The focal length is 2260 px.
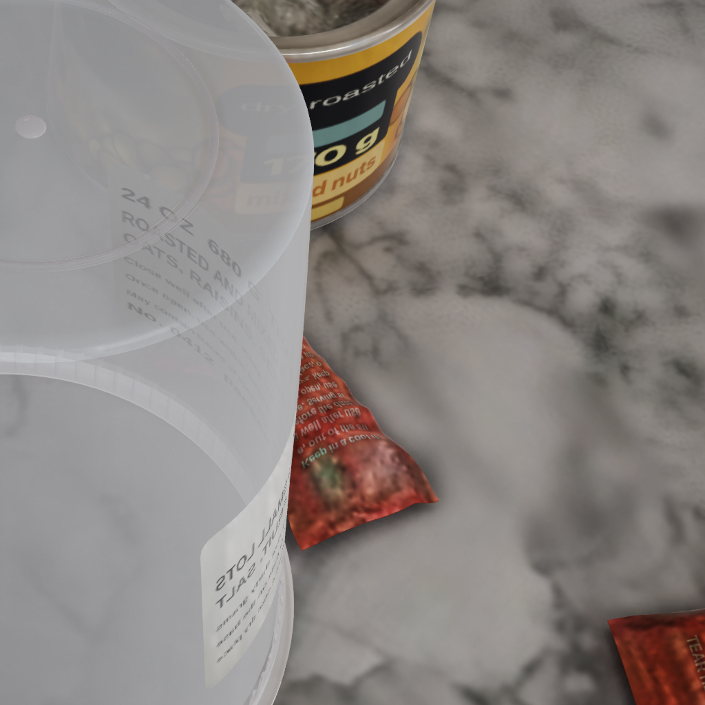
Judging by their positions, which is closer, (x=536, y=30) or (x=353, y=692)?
(x=353, y=692)

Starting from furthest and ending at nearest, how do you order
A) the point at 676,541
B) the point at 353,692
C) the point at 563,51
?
the point at 563,51 > the point at 676,541 > the point at 353,692

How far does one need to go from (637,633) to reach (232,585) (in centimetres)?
11.1

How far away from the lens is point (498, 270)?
0.515 m

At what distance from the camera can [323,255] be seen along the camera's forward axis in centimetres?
51.0

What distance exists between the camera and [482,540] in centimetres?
47.0

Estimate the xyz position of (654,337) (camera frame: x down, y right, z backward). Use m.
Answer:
(-0.003, 0.068, -0.510)

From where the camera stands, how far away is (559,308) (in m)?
0.511

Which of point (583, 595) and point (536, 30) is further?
point (536, 30)

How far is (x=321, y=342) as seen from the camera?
1.624 feet

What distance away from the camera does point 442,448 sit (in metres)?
0.483

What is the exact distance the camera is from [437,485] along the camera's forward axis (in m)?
0.477

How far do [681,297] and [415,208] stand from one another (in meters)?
0.065

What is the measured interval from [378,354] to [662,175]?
0.093 m

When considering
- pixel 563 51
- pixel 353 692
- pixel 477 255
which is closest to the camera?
pixel 353 692

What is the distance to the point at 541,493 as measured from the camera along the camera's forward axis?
479mm

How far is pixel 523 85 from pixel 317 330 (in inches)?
3.75

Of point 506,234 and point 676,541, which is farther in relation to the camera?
point 506,234

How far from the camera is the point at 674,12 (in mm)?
576

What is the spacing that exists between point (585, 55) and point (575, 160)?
36mm

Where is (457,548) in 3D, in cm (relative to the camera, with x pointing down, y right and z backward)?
(4.1, 2.2, -46.8)

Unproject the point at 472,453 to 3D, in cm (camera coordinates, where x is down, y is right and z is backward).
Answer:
(2.2, 2.6, -48.3)
